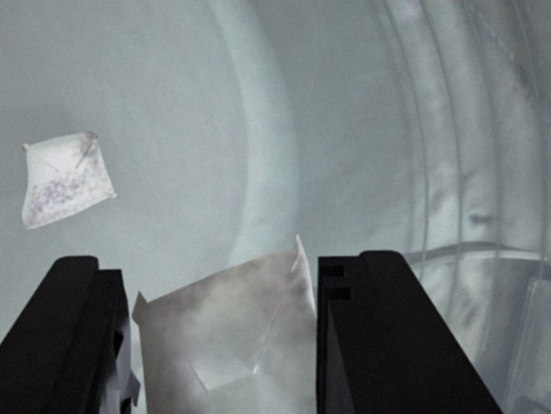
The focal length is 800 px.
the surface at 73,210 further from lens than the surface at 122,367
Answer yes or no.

Yes.

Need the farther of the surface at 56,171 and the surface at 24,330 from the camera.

surface at 56,171

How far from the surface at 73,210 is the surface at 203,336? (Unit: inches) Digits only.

4.8

